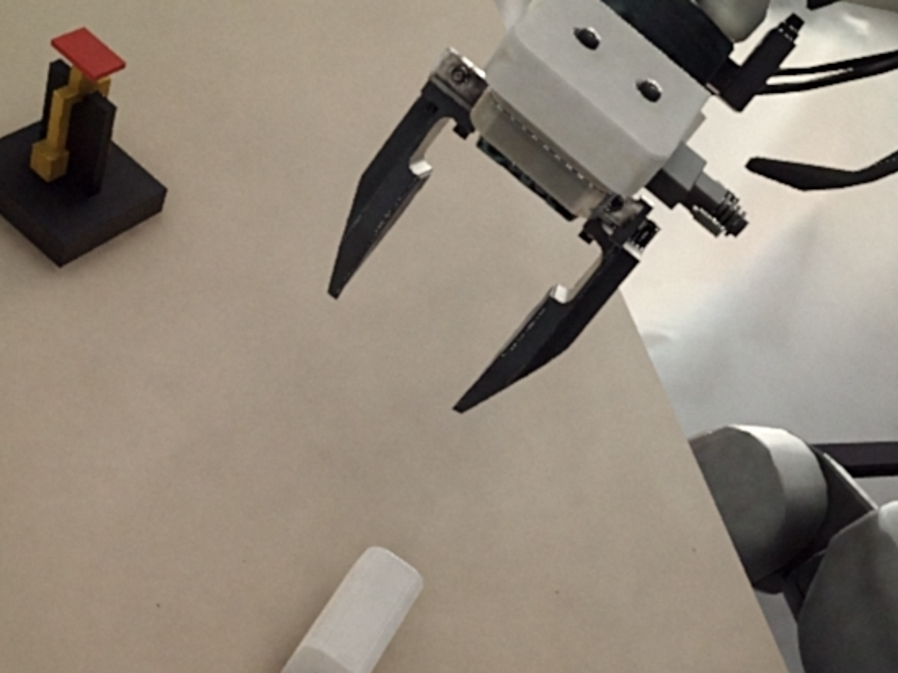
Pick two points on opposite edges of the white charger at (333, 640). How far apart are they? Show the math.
Real size ≈ 2.4 cm
Endpoints: (311, 625), (373, 667)
Apparent size = sqrt((373 - 311)^2 + (667 - 625)^2) = 75 px
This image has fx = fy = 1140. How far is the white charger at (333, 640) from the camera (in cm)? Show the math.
Distance from the camera = focal length * real size / apparent size = 1140 * 2.4 / 75 = 36.5 cm
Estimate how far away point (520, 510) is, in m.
0.465
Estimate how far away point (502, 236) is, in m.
0.559
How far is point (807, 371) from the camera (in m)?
1.870
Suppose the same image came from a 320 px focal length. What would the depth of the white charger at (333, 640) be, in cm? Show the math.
Distance from the camera = focal length * real size / apparent size = 320 * 2.4 / 75 = 10.2 cm
